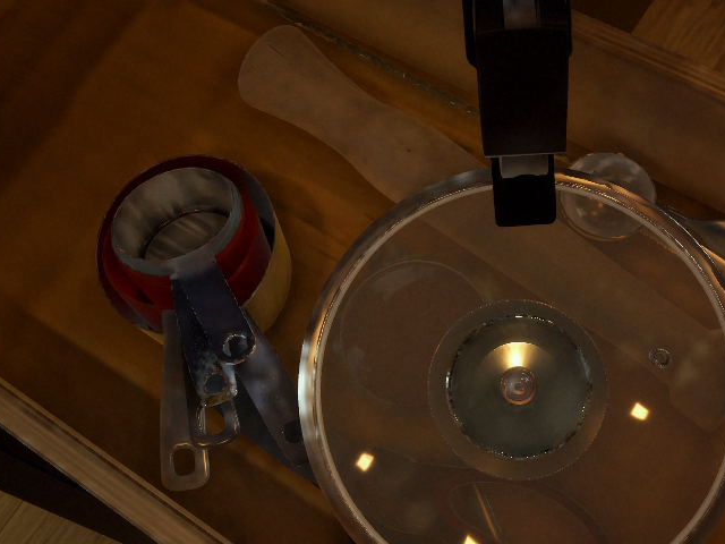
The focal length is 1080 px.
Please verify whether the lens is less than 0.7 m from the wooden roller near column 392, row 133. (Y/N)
Y
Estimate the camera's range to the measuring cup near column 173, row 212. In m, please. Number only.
0.516
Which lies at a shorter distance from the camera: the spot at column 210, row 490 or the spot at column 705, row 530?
spot at column 705, row 530
